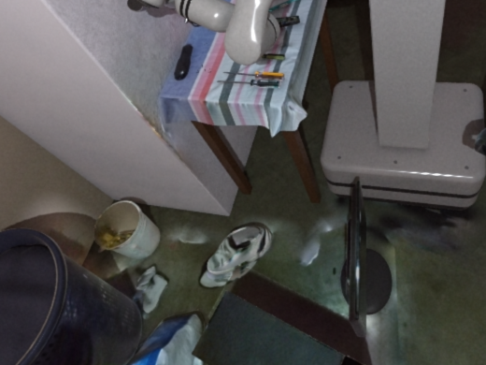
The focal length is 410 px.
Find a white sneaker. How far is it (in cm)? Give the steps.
Location: (229, 253)
Edges: (207, 264), (271, 232)
Size in the image = sqrt((271 - 207)^2 + (264 - 232)^2) = 72 px
Actual size ≈ 26.1 cm
Depth = focal length * actual size / size in the image = 410 * 26.1 / 72 = 148.6 cm
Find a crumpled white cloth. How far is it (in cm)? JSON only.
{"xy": [147, 295], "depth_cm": 151.5}
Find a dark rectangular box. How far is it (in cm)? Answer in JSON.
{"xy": [237, 333], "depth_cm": 102.9}
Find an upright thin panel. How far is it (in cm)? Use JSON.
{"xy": [370, 284], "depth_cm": 137.6}
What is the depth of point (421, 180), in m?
1.302
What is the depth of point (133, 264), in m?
1.629
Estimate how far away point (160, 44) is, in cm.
114.5
